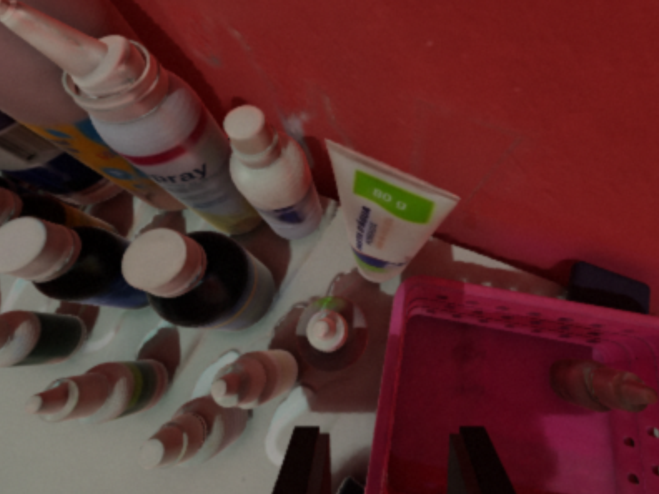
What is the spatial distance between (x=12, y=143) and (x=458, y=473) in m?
0.27

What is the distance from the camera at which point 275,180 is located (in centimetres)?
16.3

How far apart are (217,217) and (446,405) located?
18.6 cm

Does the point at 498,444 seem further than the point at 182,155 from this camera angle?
Yes

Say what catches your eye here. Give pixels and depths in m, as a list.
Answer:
- white ointment tube [391,240]: 0.142 m
- large dark bottle [218,303]: 0.168 m
- white spray bottle nozzle [85,60]: 0.120 m
- dropper bottle [273,365]: 0.170 m

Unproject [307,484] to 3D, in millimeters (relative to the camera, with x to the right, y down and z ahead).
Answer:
(-3, 51, 77)

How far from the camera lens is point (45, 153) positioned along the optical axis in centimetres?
21.4

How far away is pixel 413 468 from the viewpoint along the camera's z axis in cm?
19.1

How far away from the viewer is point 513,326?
194mm

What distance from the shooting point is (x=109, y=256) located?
0.627ft

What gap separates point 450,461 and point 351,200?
0.09 m

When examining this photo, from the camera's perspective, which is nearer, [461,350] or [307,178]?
[307,178]

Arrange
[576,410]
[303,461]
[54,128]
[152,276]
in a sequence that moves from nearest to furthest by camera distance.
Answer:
[303,461]
[152,276]
[54,128]
[576,410]

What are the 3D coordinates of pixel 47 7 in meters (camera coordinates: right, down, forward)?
(-0.105, -0.094, 0.128)

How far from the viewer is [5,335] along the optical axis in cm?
20.0

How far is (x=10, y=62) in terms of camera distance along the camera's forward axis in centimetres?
13.2

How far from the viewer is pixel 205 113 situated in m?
0.16

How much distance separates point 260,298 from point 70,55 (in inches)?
5.50
